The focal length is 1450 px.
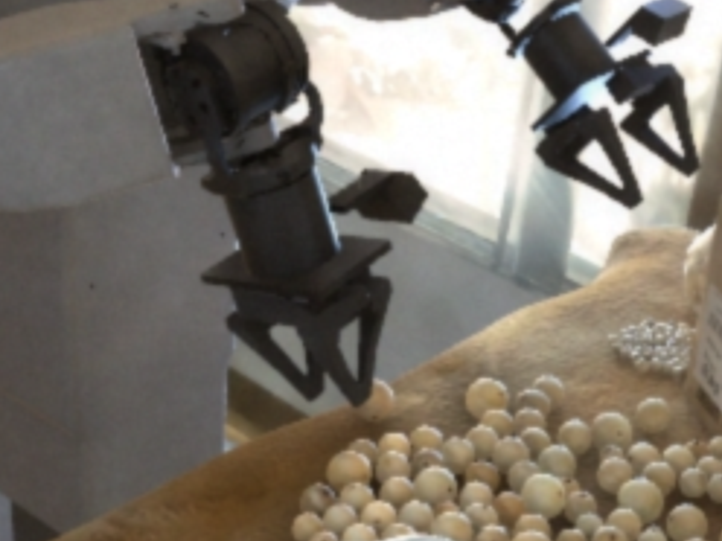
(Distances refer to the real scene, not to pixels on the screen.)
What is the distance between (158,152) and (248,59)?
7.2cm

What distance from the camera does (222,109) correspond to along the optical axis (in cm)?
80.3

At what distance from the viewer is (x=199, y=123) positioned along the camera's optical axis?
80.4 centimetres

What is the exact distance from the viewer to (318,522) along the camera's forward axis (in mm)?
920

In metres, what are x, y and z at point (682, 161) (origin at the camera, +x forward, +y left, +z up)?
(1.167, -0.261, 0.089)

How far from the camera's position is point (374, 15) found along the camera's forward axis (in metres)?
1.22

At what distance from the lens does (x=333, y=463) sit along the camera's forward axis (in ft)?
3.17

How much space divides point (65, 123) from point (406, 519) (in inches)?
13.03

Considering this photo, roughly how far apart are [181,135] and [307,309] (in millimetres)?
126

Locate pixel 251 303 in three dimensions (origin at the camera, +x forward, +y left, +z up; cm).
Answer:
(86.9, 6.5, -2.0)

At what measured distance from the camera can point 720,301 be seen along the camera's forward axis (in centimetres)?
104.8

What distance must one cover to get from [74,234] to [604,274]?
1.593 ft

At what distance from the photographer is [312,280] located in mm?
834

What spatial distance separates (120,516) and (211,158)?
250mm

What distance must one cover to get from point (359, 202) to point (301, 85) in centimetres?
9.4

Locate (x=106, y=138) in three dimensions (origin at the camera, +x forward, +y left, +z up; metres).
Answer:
(0.801, 0.138, 0.072)

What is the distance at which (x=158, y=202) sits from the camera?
1142 millimetres

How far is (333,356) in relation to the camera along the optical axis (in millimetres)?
856
